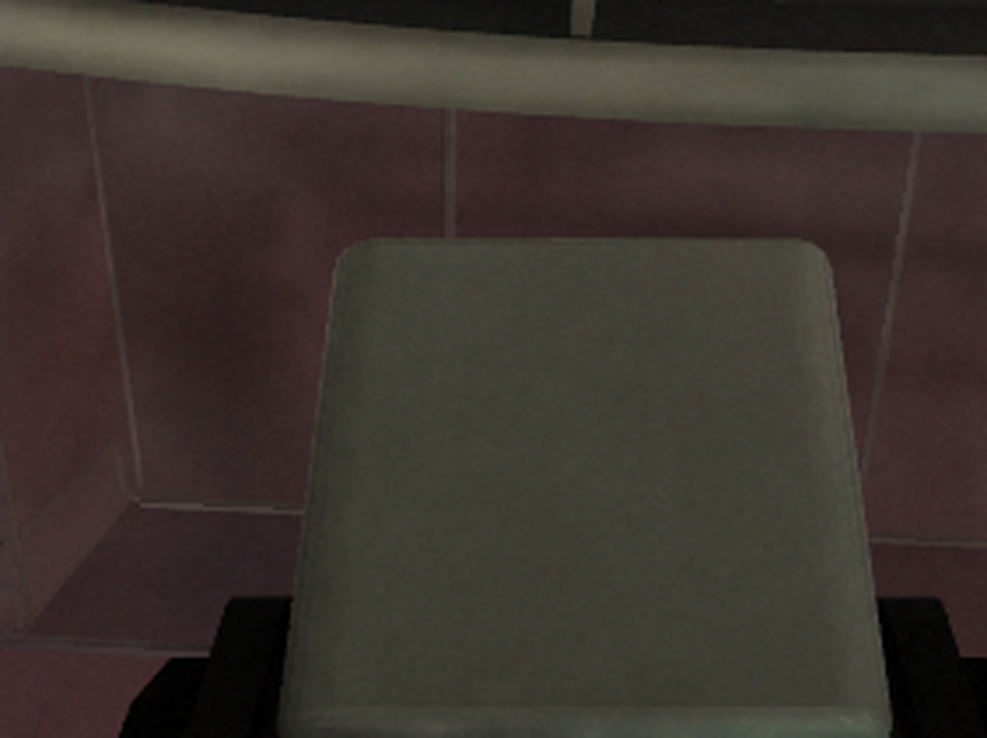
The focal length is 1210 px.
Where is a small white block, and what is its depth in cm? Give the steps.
Pixel: (575, 564)
Opposite edges: (294, 599), (875, 599)
Size in the image = 875 - 294 = 581 px
Actual size ~ 4.7 cm
Distance = focal length * actual size / size in the image = 1210 * 4.7 / 581 = 9.8 cm
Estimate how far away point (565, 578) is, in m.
0.10
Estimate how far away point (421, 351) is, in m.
0.11
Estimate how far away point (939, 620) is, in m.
0.10
